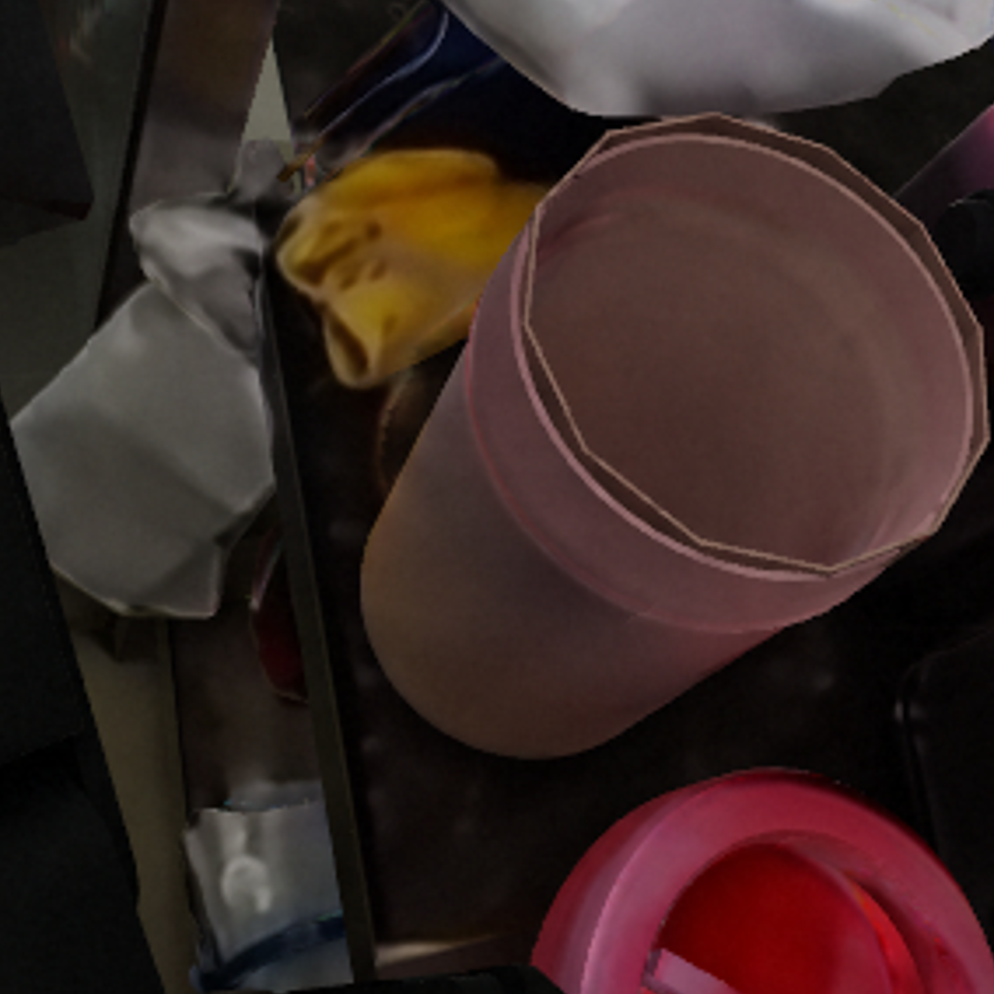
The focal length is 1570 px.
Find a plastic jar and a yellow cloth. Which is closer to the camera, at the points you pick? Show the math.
Plastic jar: pixel (771, 449), depth ≈ 60.1 cm
Yellow cloth: pixel (383, 295), depth ≈ 68.1 cm
Depths: 60.1 < 68.1
Closer: plastic jar
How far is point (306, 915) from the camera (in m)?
0.909
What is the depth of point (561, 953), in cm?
45.7
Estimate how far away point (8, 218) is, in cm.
31.7
